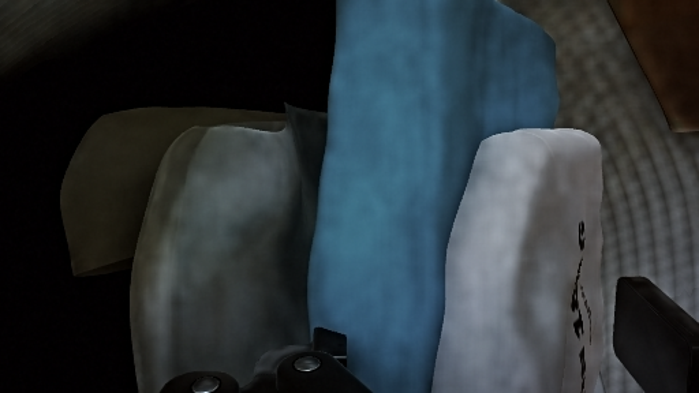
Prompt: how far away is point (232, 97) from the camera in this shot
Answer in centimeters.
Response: approx. 20.3 cm

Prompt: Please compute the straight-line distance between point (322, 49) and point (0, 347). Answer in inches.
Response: approx. 5.2 in

